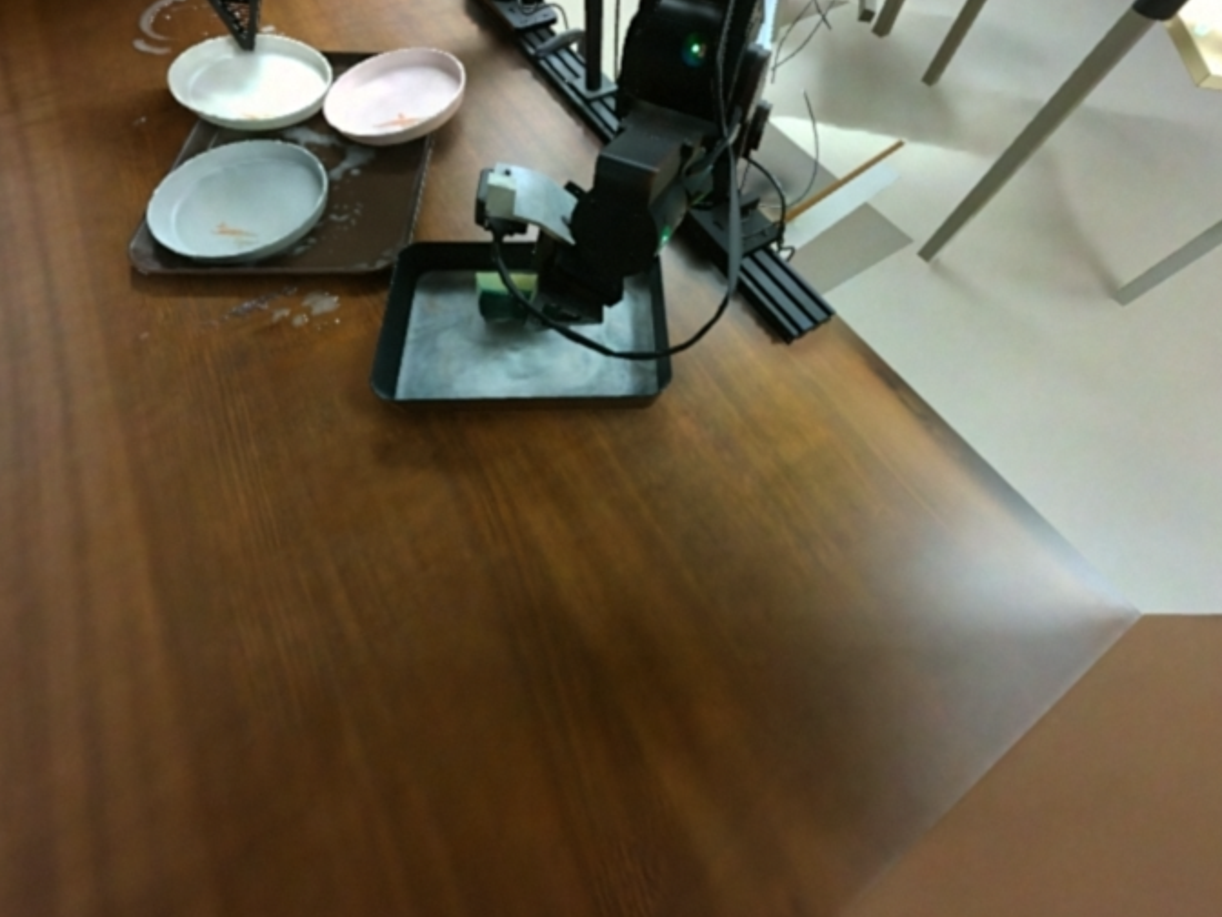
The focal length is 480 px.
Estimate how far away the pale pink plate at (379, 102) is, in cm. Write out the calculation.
Actual size ~ 18.4 cm
Edges: (328, 120), (463, 74)
Size in the image = sqrt((463 - 328)**2 + (120 - 74)**2) = 143 px
Depth = focal length * actual size / size in the image = 480 * 18.4 / 143 = 61.8 cm
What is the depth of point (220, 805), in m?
0.326
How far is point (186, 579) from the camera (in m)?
0.388
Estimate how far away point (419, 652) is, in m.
0.370
